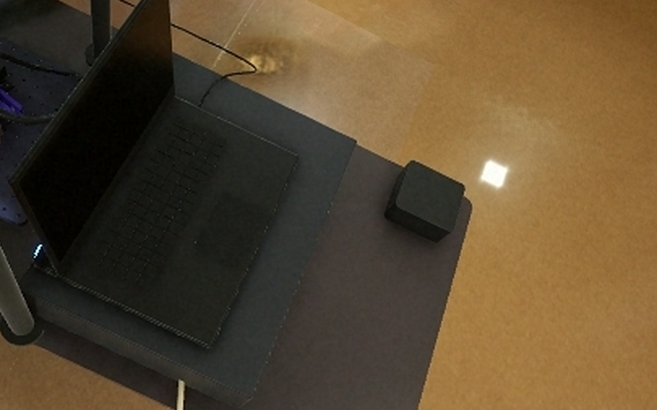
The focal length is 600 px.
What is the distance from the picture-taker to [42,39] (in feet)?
3.494

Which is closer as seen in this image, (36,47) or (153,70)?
(153,70)

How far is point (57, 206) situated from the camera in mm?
681

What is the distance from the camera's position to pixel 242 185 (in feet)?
3.018

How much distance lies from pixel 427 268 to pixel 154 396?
531 millimetres

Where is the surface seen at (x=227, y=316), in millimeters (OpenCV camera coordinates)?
(-144, 160, 832)

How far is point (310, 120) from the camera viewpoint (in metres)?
1.039

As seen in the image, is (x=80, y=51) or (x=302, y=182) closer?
(x=302, y=182)

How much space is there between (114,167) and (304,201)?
0.303m

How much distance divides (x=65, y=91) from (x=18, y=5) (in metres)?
0.219

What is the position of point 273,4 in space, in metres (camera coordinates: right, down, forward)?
(-0.226, -0.801, 2.427)

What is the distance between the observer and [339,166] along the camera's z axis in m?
1.015

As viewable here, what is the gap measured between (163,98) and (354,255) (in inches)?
16.69

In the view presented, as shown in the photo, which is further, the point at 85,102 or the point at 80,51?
the point at 80,51

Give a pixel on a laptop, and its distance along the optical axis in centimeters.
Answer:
(179,188), 88.1 centimeters

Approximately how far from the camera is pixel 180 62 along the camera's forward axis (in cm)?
101.0

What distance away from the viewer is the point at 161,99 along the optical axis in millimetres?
899

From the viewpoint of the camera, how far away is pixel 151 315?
30.78 inches
